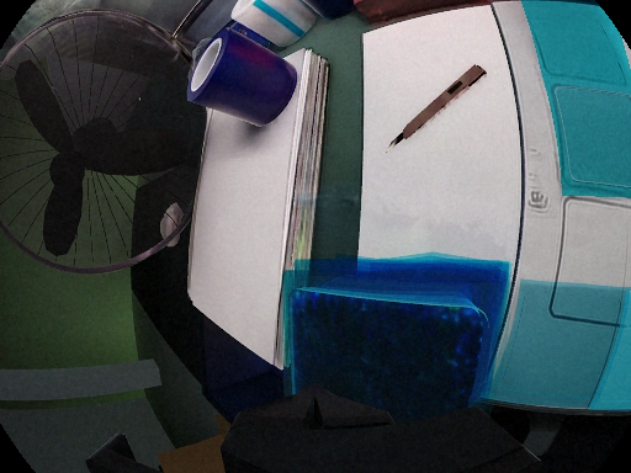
Q: what's the gap in depth from the white sheet at [415, 202] to the spot at pixel [306, 179]
(A) 9.0 cm
(B) 18.9 cm
(C) 39.6 cm
A: (A)
Q: The spot at pixel [430, 60] and the spot at pixel [222, 182]: which one is nearer to the camera?
(A) the spot at pixel [430, 60]
(B) the spot at pixel [222, 182]
A: (A)
Q: Report the depth value at the blue film roll at [268, 81].
(A) 30.2 cm
(B) 20.5 cm
(C) 14.0 cm
(D) 9.5 cm
A: (A)
Q: Depth-wise, the spot at pixel [408, 96] or the spot at pixel [466, 90]: which comes first?
(A) the spot at pixel [466, 90]
(B) the spot at pixel [408, 96]
A: (A)
Q: At what distance from the camera does the spot at pixel [494, 75] appear?
(A) 162.8 cm
(B) 80.0 cm
(C) 39.4 cm
(D) 19.3 cm
A: (D)
Q: So how far away from us is the spot at pixel [503, 49] in this picture?
(A) 18.0 cm
(B) 35.1 cm
A: (A)
Q: Checking: how far is the white sheet at [415, 202] from the spot at pixel [494, 75]?
(A) 9.3 cm
(B) 18.5 cm
A: (B)
